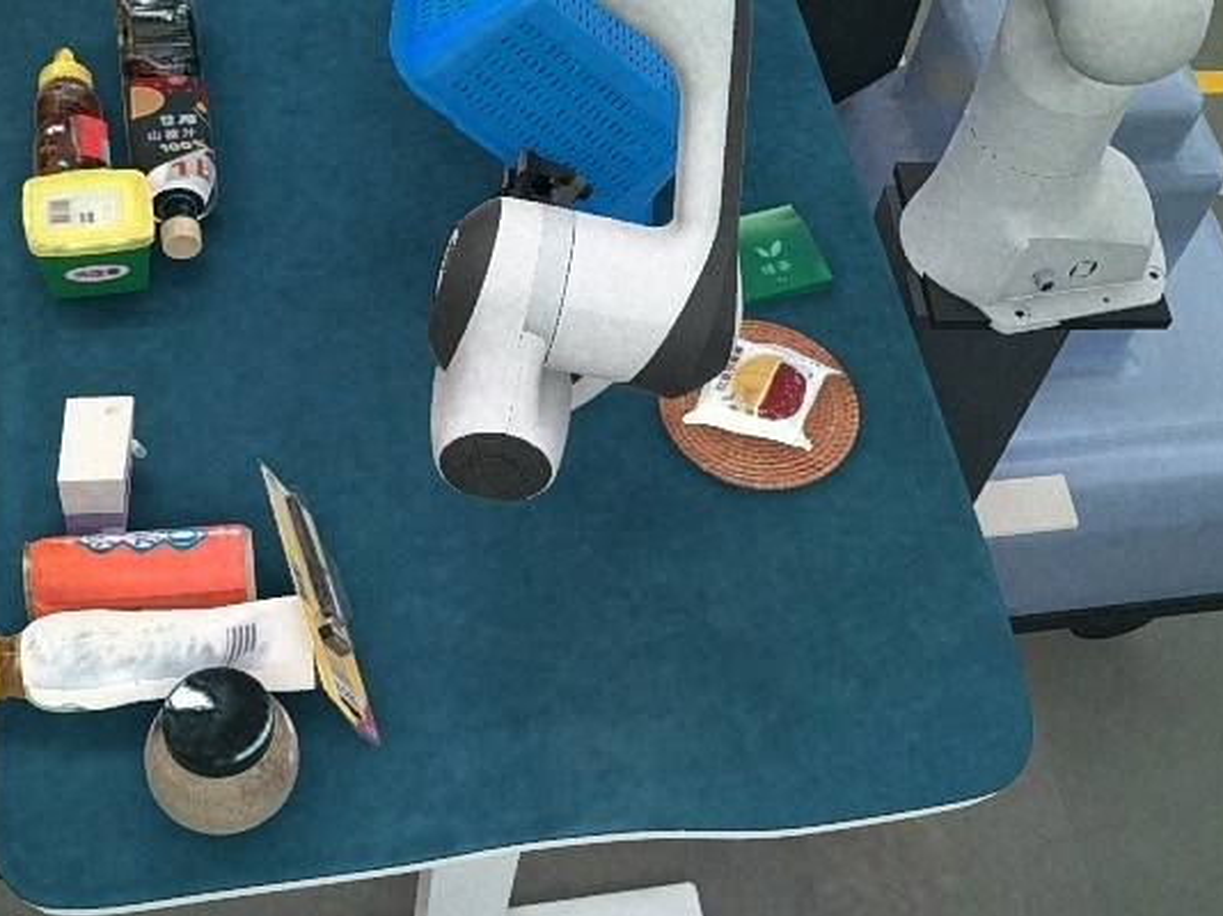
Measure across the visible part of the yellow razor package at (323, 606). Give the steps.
Actual size ≈ 18.0 cm
Edges: (290, 487), (361, 737)
Apparent size = √((361 − 290)² + (737 − 487)²) = 260 px
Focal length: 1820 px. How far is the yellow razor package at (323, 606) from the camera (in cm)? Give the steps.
Depth = focal length × actual size ÷ apparent size = 1820 × 18.0 ÷ 260 = 126.0 cm
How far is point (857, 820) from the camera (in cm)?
124.3
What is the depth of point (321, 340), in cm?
138.2
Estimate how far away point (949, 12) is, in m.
1.688
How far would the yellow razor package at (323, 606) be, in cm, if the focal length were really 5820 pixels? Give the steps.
Depth = focal length × actual size ÷ apparent size = 5820 × 18.0 ÷ 260 = 402.9 cm
